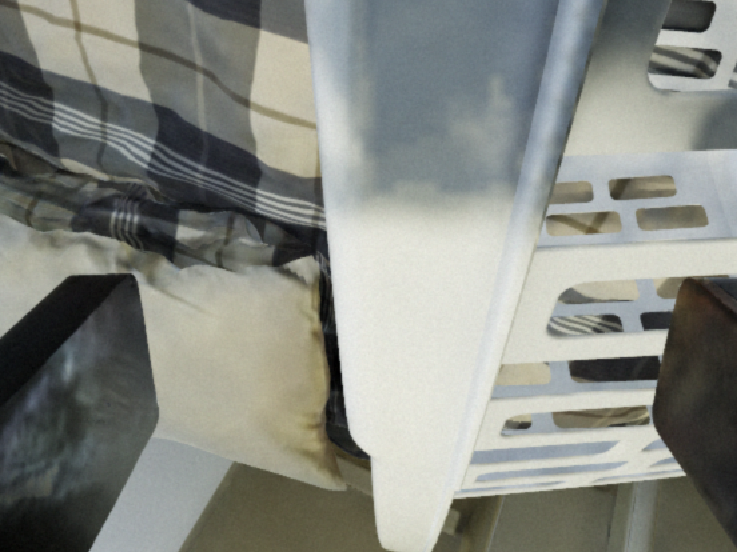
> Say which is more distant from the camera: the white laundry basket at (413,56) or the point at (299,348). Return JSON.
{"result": "point at (299,348)"}
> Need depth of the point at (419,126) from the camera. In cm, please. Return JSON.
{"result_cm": 6.2}
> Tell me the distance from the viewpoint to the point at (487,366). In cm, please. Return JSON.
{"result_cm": 8.6}
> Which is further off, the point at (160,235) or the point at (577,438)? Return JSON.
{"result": "point at (160,235)"}
